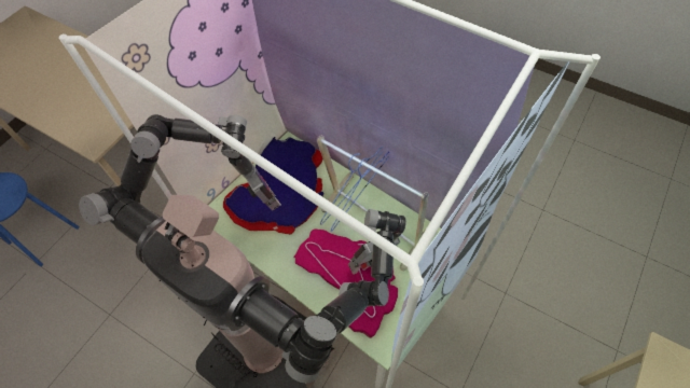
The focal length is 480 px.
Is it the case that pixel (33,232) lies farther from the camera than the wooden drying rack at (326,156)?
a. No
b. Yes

b

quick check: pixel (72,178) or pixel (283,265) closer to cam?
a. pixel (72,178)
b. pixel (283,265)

b

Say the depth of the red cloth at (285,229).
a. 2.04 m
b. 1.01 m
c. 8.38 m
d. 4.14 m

a

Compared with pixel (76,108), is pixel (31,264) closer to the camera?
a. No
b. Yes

a

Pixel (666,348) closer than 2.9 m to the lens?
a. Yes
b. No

a

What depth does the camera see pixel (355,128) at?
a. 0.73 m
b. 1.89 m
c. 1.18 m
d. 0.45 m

b

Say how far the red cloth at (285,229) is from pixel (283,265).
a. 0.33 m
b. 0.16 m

b

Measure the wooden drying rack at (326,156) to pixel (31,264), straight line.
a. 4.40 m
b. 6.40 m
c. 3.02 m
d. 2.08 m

d

